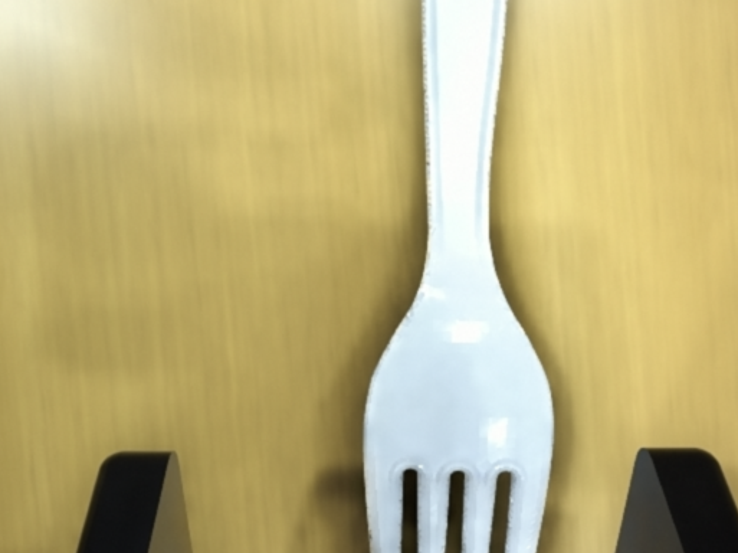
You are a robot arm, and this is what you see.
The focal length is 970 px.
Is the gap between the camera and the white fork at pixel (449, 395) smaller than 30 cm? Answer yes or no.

Yes

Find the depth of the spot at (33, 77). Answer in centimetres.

About 13.7 cm

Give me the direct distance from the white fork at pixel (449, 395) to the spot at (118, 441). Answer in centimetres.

About 5.0 cm

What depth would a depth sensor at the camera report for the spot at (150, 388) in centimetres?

About 13.9 cm

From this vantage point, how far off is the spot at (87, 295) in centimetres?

About 13.8 cm

